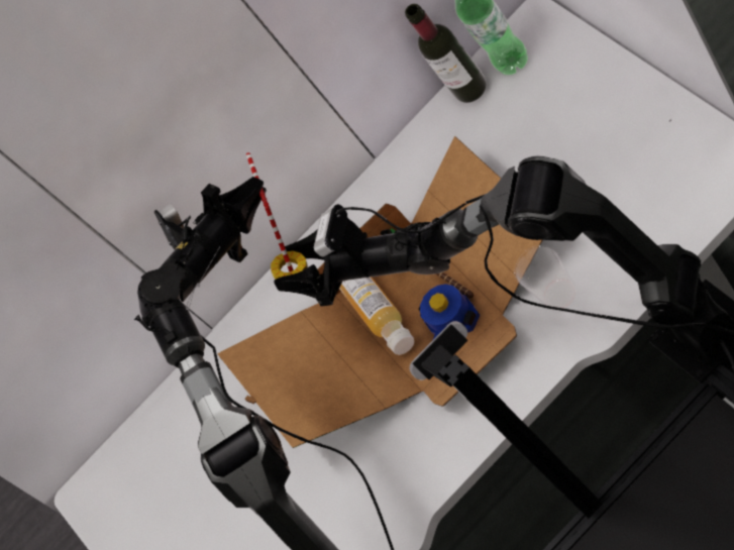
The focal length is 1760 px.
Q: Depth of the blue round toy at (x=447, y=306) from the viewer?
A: about 2.73 metres
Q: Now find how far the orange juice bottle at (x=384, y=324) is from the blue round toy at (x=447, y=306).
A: about 0.11 metres
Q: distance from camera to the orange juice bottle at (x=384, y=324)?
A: about 2.76 metres
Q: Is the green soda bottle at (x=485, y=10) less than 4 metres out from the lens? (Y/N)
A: Y
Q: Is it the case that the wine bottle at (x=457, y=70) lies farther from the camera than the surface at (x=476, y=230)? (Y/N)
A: Y
